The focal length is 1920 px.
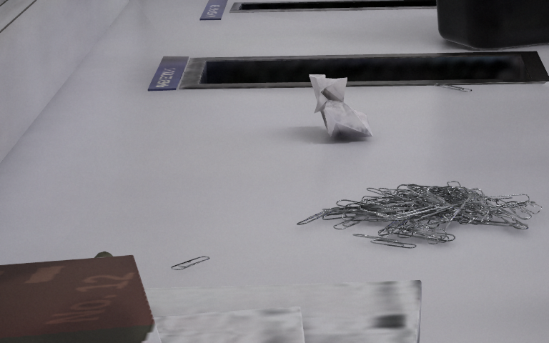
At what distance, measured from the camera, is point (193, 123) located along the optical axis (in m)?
1.650

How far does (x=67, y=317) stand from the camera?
2.437ft

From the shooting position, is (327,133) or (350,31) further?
(350,31)

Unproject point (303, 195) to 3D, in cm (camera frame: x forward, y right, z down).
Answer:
(139.2, 2.1, 1.7)

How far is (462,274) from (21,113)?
55.2 centimetres

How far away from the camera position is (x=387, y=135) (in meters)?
1.581

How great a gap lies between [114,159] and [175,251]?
0.282m

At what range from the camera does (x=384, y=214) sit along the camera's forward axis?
51.21 inches

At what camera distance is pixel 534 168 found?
1.454m

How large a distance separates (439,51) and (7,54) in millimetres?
560

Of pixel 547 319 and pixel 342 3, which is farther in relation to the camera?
pixel 342 3

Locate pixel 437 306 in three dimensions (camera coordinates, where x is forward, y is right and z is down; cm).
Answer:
(112.3, 9.5, 7.9)

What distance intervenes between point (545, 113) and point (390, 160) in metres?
0.216

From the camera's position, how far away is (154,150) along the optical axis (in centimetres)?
155.1

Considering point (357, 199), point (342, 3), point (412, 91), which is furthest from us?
point (342, 3)

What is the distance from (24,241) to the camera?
4.229 feet

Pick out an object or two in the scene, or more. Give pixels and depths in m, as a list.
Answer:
- crumpled white paper [334,105]: 1.551 m

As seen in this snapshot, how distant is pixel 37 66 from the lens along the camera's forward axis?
169.7 cm
